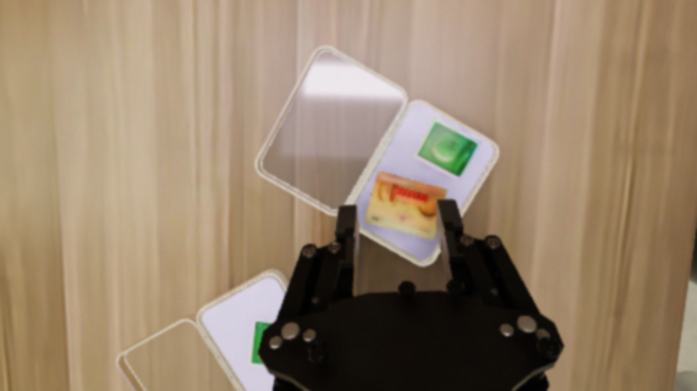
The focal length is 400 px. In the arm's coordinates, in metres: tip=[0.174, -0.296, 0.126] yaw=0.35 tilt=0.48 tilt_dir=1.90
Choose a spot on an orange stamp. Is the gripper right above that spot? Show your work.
Orange stamp: at (393, 212)
Going straight down, the gripper lands at: (394, 199)
Error right in the picture ≈ -0.002 m
Error up in the picture ≈ -0.008 m
Picture right, in the arm's axes = (cos(yaw), sin(yaw)) = (cos(0.35), sin(0.35)) = (0.939, 0.343)
Picture up, in the arm's axes = (-sin(yaw), cos(yaw)) = (-0.343, 0.939)
Move = error right · picture right + error up · picture up = -0.002 · (0.939, 0.343) + (-0.008) · (-0.343, 0.939) = (0.001, -0.008) m
Target = tip + move = (0.174, -0.296) + (0.001, -0.008) = (0.175, -0.304) m
Distance to move = √(0.001² + (-0.008)²) = 0.008 m
Lined up (within 0.02 m)? 0.008 < 0.02, so yes
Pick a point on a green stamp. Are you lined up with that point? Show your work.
Green stamp: at (453, 150)
Going straight down, the gripper lands at: (394, 199)
Error right in the picture ≈ 0.034 m
Error up in the picture ≈ 0.025 m
Picture right, in the arm's axes = (cos(yaw), sin(yaw)) = (cos(0.35), sin(0.35)) = (0.939, 0.343)
Picture up, in the arm's axes = (-sin(yaw), cos(yaw)) = (-0.343, 0.939)
Move = error right · picture right + error up · picture up = 0.034 · (0.939, 0.343) + 0.025 · (-0.343, 0.939) = (0.023, 0.035) m
Target = tip + move = (0.174, -0.296) + (0.023, 0.035) = (0.197, -0.261) m
Distance to move = √(0.023² + 0.035²) = 0.042 m
Lined up (within 0.02 m)? 0.042 ≥ 0.02, so no
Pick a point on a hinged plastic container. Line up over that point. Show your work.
Hinged plastic container: at (332, 97)
Going straight down, the gripper lands at: (394, 199)
Error right in the picture ≈ -0.032 m
Error up in the picture ≈ 0.058 m
Picture right, in the arm's axes = (cos(yaw), sin(yaw)) = (cos(0.35), sin(0.35)) = (0.939, 0.343)
Picture up, in the arm's axes = (-sin(yaw), cos(yaw)) = (-0.343, 0.939)
Move = error right · picture right + error up · picture up = -0.032 · (0.939, 0.343) + 0.058 · (-0.343, 0.939) = (-0.050, 0.043) m
Target = tip + move = (0.174, -0.296) + (-0.050, 0.043) = (0.124, -0.253) m
Distance to move = √((-0.050)² + 0.043²) = 0.066 m
Lined up before the move (within 0.02 m)? 0.066 ≥ 0.02, so no
